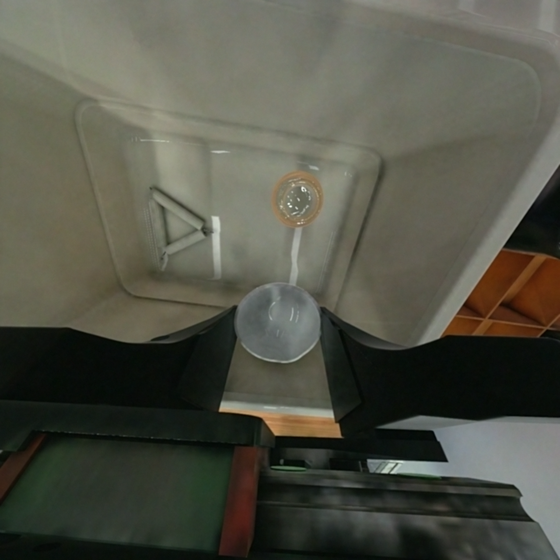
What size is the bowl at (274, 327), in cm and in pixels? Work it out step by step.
Actual size ≈ 6.5 cm
Edge pixels: (234, 316), (321, 327)
Size in the image = √((321 − 234)² + (327 − 316)²) = 88 px
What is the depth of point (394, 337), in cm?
12.4
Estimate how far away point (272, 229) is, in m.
0.216
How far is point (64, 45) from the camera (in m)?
0.085
